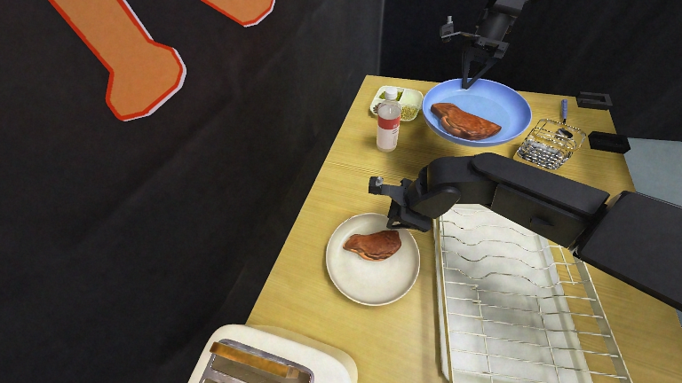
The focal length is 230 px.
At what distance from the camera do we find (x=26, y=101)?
219mm

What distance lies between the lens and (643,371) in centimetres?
40.8

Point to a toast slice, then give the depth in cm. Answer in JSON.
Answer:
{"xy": [277, 370], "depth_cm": 30.0}

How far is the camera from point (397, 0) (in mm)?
1190

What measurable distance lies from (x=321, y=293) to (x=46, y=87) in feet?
1.680

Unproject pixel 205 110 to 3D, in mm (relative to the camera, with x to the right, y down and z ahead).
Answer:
(-229, -137, 394)

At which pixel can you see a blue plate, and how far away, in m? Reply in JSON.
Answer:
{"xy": [512, 107], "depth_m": 0.519}

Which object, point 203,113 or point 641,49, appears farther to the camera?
point 641,49

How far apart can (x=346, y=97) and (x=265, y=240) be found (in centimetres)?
70.1

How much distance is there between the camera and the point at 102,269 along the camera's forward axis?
329 millimetres

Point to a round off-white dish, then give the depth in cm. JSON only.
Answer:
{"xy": [358, 283], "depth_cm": 53.1}

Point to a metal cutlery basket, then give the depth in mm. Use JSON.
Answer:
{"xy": [534, 160], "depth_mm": 650}

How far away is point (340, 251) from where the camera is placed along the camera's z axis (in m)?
0.574

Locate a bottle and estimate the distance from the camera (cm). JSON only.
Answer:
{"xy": [384, 127], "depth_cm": 64.6}

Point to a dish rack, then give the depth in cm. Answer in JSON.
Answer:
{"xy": [586, 277], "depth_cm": 42.4}

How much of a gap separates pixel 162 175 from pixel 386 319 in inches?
19.32

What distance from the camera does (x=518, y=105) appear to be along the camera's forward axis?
511 millimetres

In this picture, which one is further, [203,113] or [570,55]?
[570,55]

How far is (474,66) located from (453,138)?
126.1cm

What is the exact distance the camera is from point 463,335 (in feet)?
1.482

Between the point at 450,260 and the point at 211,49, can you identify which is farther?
the point at 450,260

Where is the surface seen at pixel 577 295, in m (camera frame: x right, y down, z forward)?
(0.485, 0.214, 0.478)

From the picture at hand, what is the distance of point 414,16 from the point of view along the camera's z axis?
1244 mm
